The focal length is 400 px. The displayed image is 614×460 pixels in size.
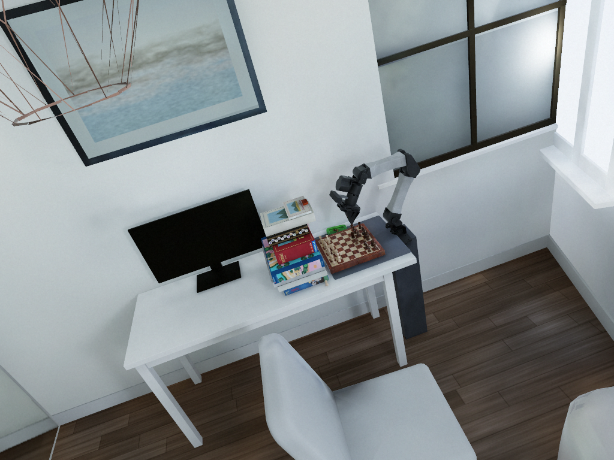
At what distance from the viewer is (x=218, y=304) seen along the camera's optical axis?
1.936 m

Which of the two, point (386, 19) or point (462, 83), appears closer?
point (386, 19)

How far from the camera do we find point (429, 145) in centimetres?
220.7

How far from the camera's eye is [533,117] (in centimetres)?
227.9

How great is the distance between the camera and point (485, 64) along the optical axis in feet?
6.755

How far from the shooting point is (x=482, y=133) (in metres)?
2.250

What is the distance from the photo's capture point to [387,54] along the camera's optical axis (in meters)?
1.921

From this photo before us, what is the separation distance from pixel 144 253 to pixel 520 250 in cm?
238.5

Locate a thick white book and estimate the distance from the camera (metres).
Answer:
(274, 225), 1.792 metres

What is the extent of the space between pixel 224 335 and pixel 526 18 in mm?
2149

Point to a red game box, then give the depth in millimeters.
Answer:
(285, 248), 1790 millimeters

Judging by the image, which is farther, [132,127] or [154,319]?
[154,319]

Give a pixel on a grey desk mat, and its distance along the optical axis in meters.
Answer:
(391,245), 1.983 meters

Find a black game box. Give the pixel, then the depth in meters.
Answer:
(300, 232), 1.825 meters

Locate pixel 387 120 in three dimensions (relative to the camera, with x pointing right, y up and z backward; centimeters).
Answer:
(42.1, 57.2, -208.2)

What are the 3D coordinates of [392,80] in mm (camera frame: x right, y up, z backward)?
(426, 746, -1986)

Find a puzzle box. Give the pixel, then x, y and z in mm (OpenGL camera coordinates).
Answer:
(282, 274), at (-107, -197, -1761)

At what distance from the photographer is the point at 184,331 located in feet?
6.018

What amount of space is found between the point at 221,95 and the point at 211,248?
773 mm

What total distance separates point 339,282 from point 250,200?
1.977 ft

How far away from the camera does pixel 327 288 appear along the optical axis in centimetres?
184.0

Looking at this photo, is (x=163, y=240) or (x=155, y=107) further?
(x=163, y=240)
